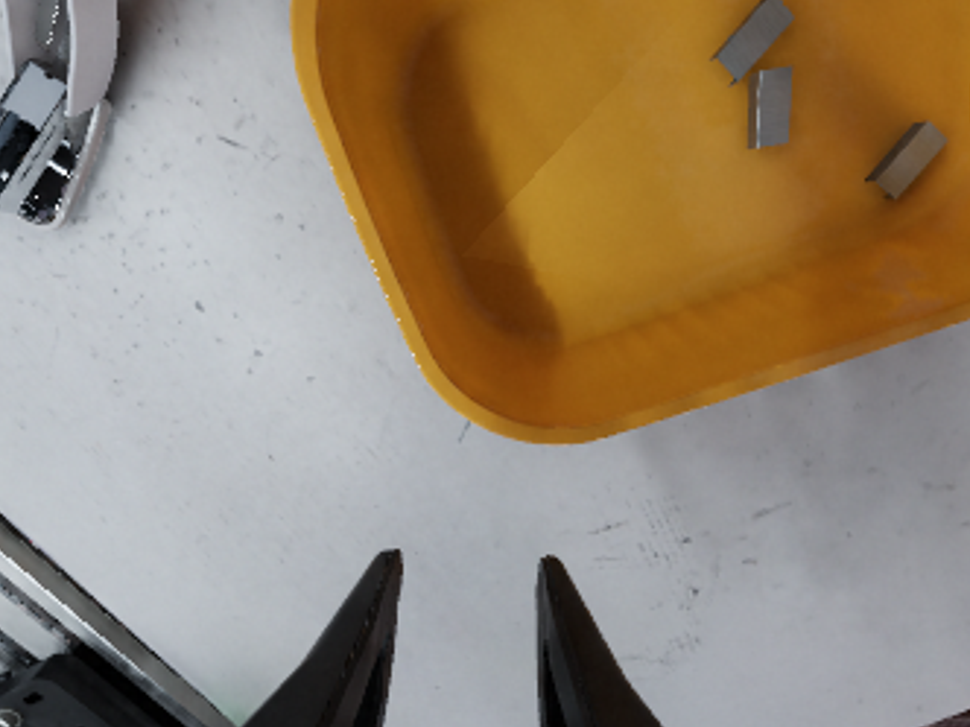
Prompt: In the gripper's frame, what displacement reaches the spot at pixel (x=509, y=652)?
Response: Right: 0.020 metres, down: 0.186 metres and forward: 0.090 metres

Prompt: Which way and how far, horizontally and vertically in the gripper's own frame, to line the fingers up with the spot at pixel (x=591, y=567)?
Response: Right: 0.063 metres and down: 0.126 metres

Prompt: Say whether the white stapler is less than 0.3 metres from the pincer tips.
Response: Yes

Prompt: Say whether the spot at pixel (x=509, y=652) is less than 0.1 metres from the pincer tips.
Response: No

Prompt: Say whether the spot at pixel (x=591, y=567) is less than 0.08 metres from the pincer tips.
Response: No

